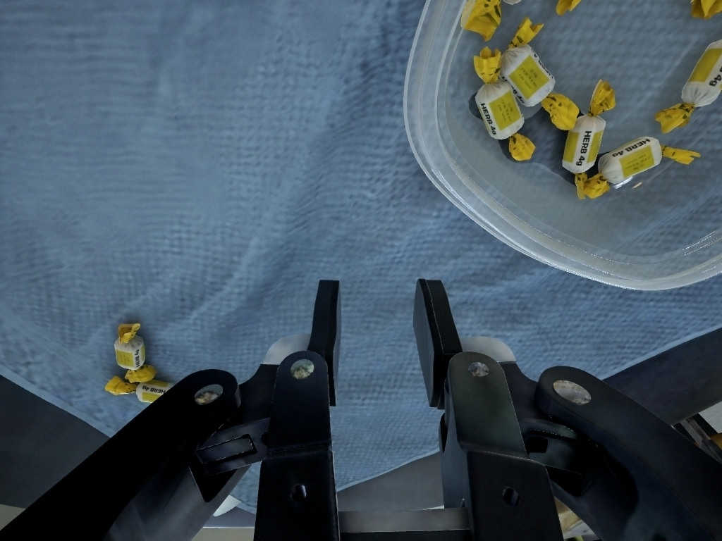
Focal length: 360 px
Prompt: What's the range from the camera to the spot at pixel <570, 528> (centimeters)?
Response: 41.0 cm

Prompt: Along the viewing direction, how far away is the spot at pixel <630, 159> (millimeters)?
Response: 173 mm

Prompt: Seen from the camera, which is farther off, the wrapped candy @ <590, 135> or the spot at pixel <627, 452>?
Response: the wrapped candy @ <590, 135>

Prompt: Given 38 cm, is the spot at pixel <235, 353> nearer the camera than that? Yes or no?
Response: yes

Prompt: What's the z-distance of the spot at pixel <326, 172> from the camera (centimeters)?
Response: 18.8 cm

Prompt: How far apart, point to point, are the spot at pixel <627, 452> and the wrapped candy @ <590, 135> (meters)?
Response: 0.147 m

